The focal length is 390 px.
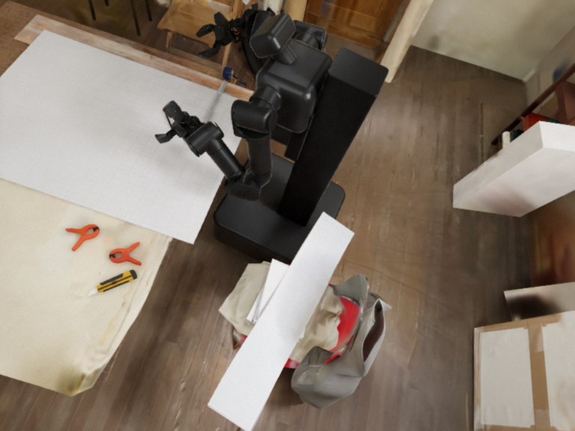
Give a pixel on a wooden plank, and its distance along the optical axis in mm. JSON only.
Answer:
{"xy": [111, 48], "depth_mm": 1907}

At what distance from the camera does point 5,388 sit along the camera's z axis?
1827mm

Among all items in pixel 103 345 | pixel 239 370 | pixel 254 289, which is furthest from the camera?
pixel 254 289

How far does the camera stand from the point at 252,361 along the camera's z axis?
1.575 meters

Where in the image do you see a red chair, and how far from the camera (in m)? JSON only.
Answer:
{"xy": [347, 307], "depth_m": 1.684}

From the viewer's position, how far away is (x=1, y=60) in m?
1.764

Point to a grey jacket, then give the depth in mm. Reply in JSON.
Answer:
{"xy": [349, 367], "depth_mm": 1432}

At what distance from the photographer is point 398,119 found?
3051 mm

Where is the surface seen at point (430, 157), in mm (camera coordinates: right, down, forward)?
(1092, -442, 2933)

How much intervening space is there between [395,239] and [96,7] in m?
2.875

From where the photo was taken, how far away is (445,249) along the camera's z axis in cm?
259.9

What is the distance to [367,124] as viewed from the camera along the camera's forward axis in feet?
9.757

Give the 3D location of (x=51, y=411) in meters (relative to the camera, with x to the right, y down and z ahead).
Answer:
(-1.117, 0.926, 1.820)

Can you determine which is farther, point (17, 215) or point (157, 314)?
point (157, 314)

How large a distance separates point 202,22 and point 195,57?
28.3cm

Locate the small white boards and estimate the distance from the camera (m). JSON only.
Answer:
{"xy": [272, 283], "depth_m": 1.716}

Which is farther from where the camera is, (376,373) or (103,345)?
(376,373)

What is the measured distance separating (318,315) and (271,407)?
0.635 m

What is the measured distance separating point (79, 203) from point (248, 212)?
838 mm

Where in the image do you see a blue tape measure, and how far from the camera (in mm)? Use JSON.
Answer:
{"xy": [226, 76], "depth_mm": 1916}

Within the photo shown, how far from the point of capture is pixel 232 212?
207.7cm

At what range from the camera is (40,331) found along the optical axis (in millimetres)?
1309

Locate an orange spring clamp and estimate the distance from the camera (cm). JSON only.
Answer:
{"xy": [84, 234], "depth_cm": 146.2}
